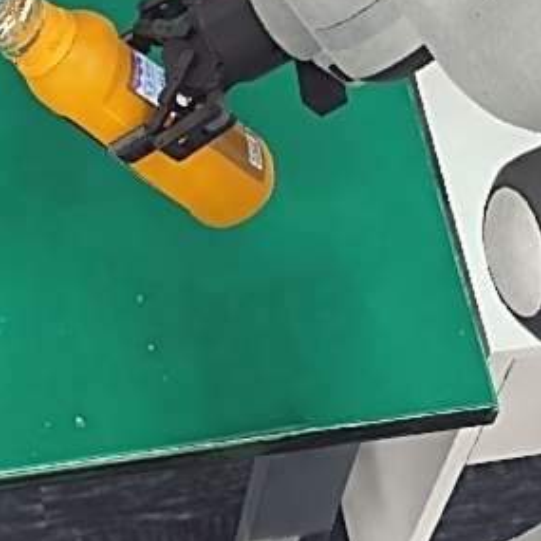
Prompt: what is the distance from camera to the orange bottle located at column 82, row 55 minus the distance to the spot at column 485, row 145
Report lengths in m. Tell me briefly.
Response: Just about -0.37 m.

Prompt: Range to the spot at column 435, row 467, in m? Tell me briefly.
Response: Around 2.04 m.

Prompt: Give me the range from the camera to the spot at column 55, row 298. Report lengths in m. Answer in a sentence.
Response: I'd say 1.76 m.

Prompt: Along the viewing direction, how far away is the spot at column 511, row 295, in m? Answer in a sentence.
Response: I'd say 1.05 m.

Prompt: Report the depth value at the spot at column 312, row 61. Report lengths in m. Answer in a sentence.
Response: It's about 1.56 m away.

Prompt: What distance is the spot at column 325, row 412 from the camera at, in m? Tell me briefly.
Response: About 1.74 m.

